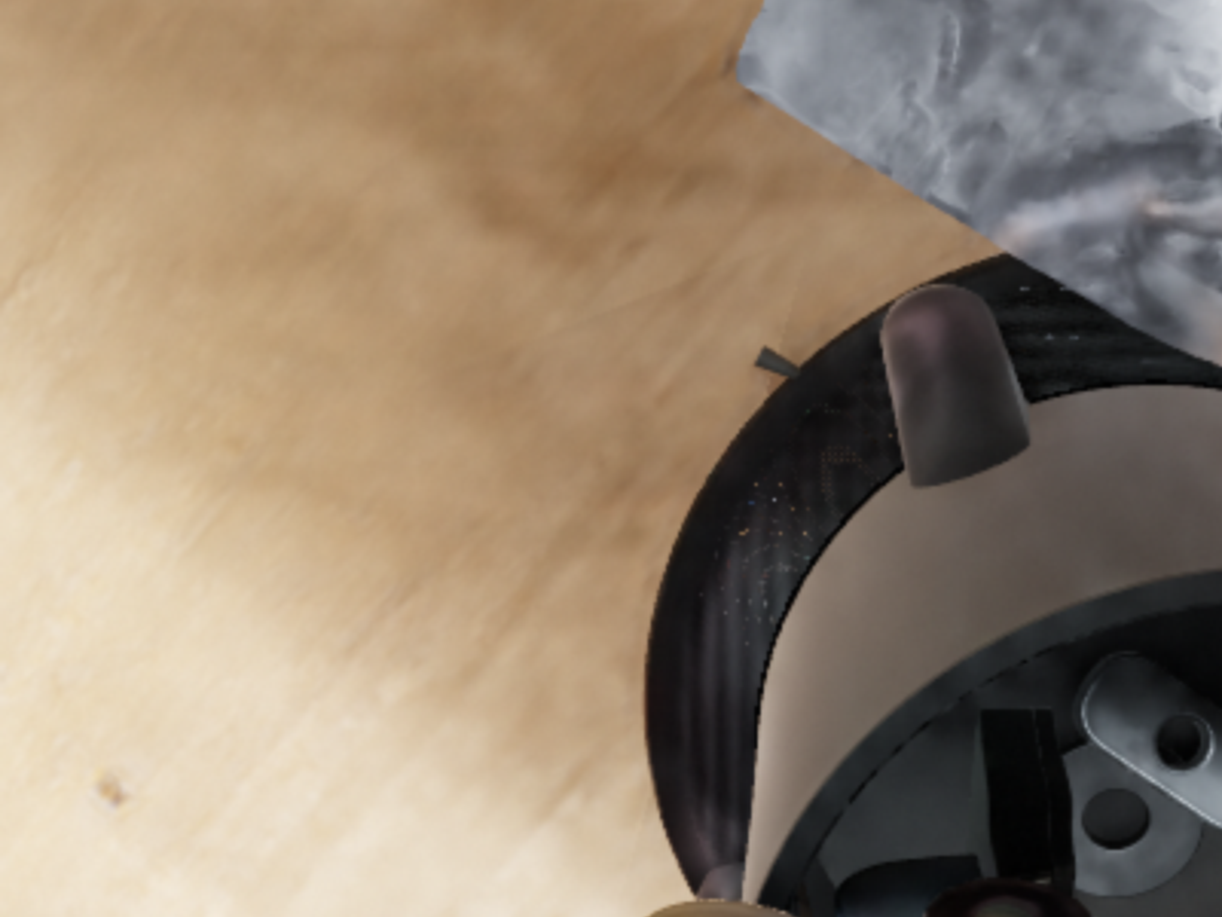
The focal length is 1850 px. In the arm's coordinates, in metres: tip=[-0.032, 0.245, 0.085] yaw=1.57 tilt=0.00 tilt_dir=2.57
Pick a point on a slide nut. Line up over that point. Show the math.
Slide nut: pixel (1217, 771)
Spot straight below the gripper: (1161, 726)
Offset right in the image ≈ 0.006 m
Offset up in the image ≈ -0.005 m
Image right, in the arm's axes = (cos(yaw), sin(yaw)) = (cos(1.57), sin(1.57)) = (0.001, 1.000)
Image up, in the arm's axes = (-sin(yaw), cos(yaw)) = (-1.000, 0.001)
Move = offset right × image right + offset up × image up = 0.006 × (0.001, 1.000) + (-0.005) × (-1.000, 0.001) = (0.005, 0.006) m
Goal = tip + move = (-0.032, 0.245) + (0.005, 0.006) = (-0.027, 0.251) m
Length of the move = √(0.005² + 0.006²) = 0.008 m
Lined up to begin with (within 0.02 m)? 0.008 < 0.02, so yes
